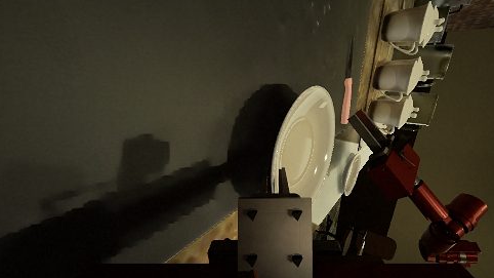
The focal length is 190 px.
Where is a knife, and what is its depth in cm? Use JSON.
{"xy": [344, 114], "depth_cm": 43.9}
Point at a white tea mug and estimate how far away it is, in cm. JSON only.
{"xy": [398, 78], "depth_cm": 55.3}
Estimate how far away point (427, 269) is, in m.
0.079
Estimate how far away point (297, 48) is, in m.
0.252
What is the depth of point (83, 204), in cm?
11.7
